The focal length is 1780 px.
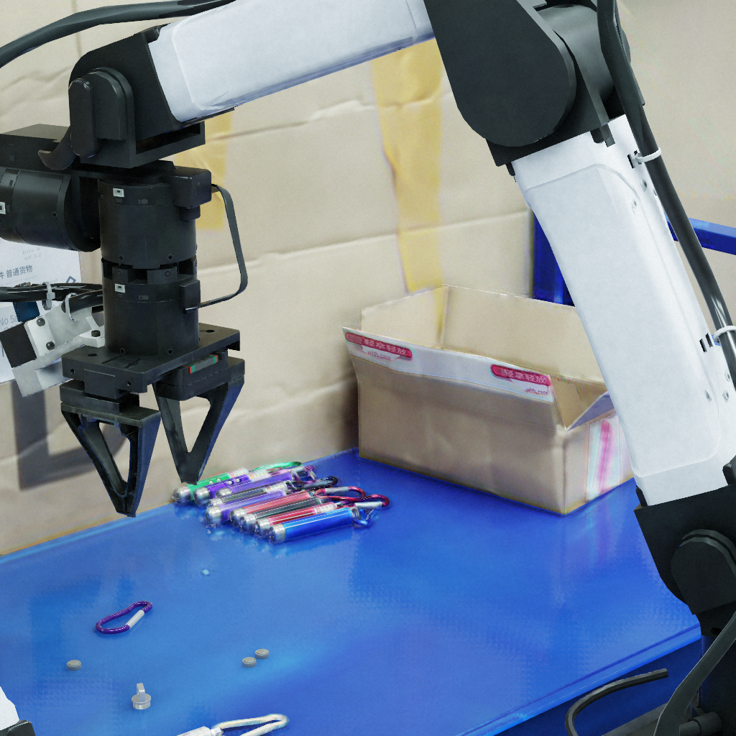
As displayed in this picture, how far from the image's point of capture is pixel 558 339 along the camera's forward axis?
1399mm

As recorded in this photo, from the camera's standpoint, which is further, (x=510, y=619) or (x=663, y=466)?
(x=510, y=619)

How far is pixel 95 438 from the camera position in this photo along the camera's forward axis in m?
1.078

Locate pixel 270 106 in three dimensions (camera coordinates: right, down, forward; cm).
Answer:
(-7.2, -19.3, 131.0)

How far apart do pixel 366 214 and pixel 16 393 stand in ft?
1.089

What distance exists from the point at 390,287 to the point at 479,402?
0.575 ft

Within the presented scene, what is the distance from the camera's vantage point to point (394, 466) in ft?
4.550

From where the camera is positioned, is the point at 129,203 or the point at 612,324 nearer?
the point at 612,324

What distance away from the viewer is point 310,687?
1055 mm

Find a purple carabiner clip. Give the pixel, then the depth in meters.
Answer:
(144,603), 1.159 meters

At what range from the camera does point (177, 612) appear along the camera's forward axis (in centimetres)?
115.2

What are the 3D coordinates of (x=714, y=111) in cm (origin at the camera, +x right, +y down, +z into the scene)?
(31.6, -23.4, 162.1)

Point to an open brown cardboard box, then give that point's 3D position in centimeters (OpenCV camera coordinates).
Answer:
(435, 415), at (5.1, 3.6, 134.5)

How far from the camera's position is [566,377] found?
138.7cm

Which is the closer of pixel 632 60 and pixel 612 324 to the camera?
pixel 612 324

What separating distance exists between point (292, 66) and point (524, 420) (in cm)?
41.5

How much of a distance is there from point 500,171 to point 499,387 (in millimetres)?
272

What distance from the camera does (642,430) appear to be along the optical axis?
0.924 metres

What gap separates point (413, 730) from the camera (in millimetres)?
1006
